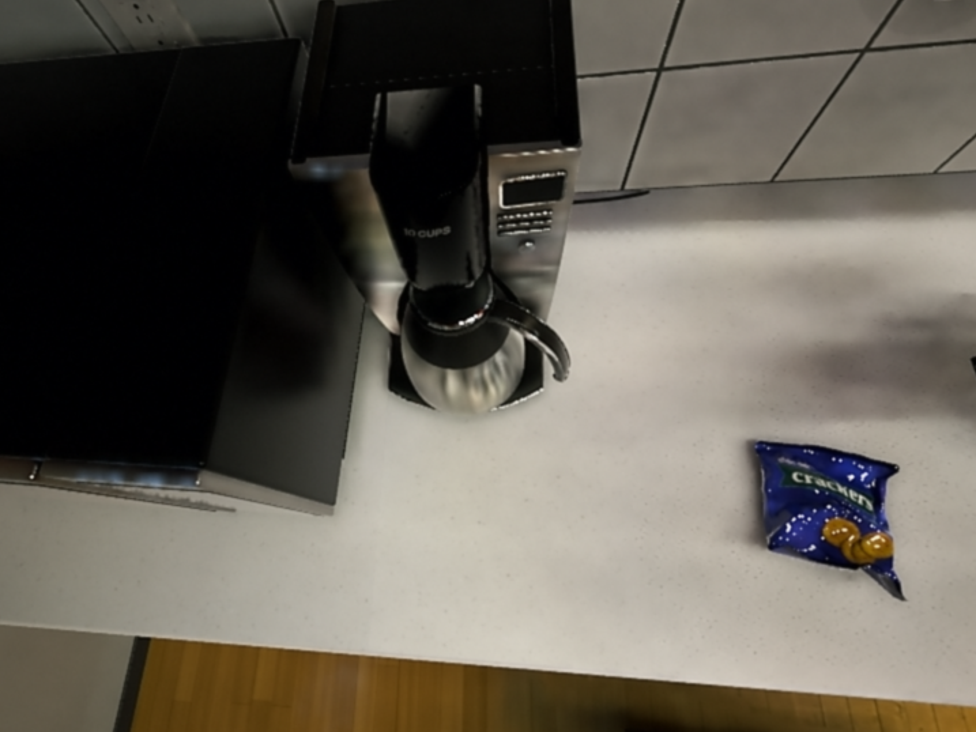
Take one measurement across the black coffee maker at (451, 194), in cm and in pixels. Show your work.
Actual span ≈ 21.0 cm
Endpoints: (307, 205), (575, 185)
Span in pixels = √((575 - 307)² + (205 - 185)²) = 269 px
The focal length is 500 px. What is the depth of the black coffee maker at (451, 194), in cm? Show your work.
Distance = focal length × actual span / span in pixels = 500 × 21.0 / 269 = 39.0 cm
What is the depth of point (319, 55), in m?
0.407
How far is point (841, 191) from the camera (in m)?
0.690
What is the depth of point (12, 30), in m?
0.547
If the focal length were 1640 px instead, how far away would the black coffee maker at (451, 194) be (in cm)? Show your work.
Distance = focal length × actual span / span in pixels = 1640 × 21.0 / 269 = 128.0 cm
